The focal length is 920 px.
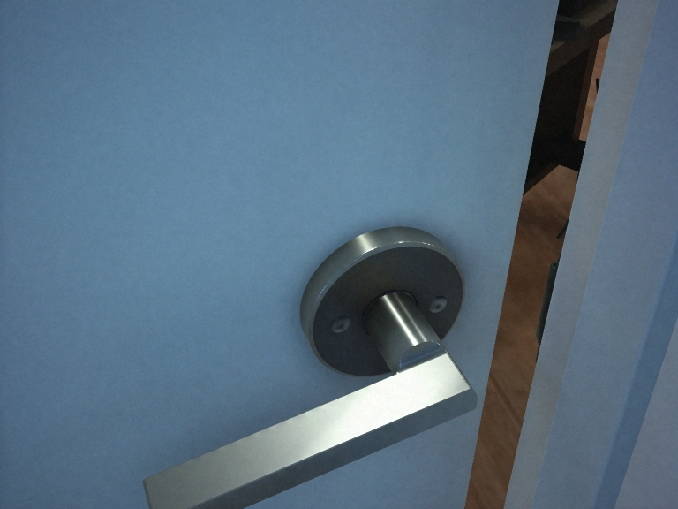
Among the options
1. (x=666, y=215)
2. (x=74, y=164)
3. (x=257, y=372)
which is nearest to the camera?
(x=666, y=215)

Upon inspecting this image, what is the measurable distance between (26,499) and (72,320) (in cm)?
8.8

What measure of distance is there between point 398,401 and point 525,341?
4.974 ft

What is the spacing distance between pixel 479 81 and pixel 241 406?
0.521ft

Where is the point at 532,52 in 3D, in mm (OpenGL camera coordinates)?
(68, 71, -326)

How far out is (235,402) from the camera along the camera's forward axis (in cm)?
37.1

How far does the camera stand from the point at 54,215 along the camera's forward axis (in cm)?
29.5

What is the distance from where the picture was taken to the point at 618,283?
11.41 inches

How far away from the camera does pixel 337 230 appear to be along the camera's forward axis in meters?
0.34

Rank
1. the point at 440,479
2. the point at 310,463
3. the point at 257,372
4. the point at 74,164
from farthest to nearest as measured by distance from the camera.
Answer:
the point at 440,479 > the point at 257,372 > the point at 310,463 > the point at 74,164

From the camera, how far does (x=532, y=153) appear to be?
81.65 inches

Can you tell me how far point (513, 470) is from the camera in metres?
0.41

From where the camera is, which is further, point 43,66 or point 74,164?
point 74,164

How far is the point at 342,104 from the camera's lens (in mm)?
310

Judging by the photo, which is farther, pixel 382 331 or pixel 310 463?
pixel 382 331

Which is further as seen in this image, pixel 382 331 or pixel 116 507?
pixel 116 507

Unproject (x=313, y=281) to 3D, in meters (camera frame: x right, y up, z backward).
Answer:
(-0.009, -0.010, -0.346)

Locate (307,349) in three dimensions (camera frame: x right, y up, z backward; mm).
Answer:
(-13, -38, -369)

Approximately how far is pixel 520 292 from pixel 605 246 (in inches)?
64.89

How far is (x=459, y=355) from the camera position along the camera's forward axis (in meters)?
0.40

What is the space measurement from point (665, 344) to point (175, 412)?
0.19 meters

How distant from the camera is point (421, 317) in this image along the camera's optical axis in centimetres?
34.3
